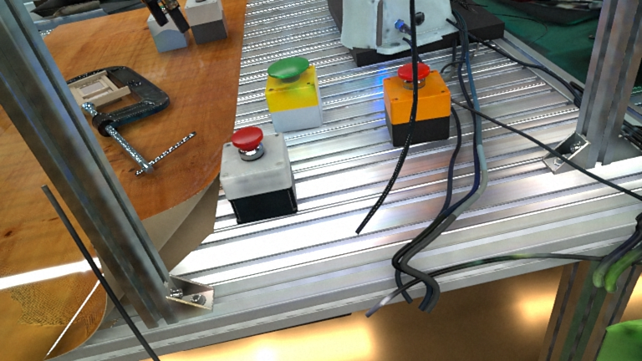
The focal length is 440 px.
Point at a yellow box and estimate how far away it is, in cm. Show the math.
Position in the image: (297, 102)
Opposite edges: (286, 58), (299, 129)
Apparent span = sqrt((299 - 286)^2 + (129 - 58)^2) = 72 px
Actual span: about 10.2 cm
Distance from the camera = focal length * actual span / apparent span = 440 * 10.2 / 72 = 62.3 cm
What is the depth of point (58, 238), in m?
0.536
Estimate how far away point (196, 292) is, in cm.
42.8
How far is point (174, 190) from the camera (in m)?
0.576
